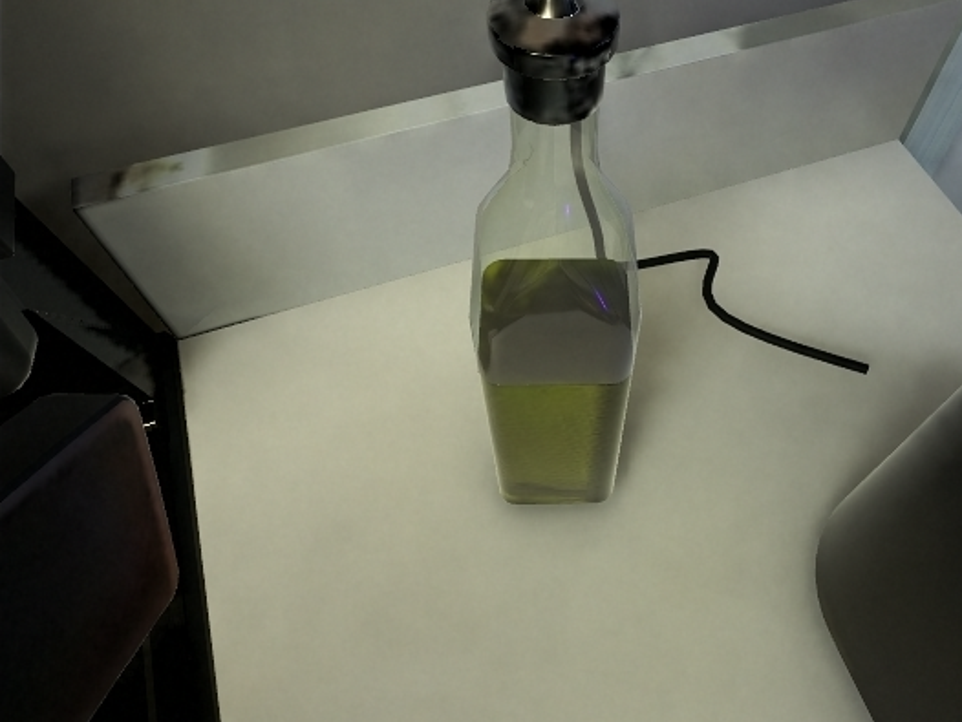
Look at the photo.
The lateral correction needed for the olive oil bottle at (536, 256) is to the left.
Measured sideways from the fingers, the position of the surface at (273, 127) is 161 millimetres left.
The side-to-side move that centers the gripper on the surface at (803, 377) is 118 millimetres right.
Along where the gripper points, the separation between its tips and the olive oil bottle at (536, 256) is 144 millimetres.
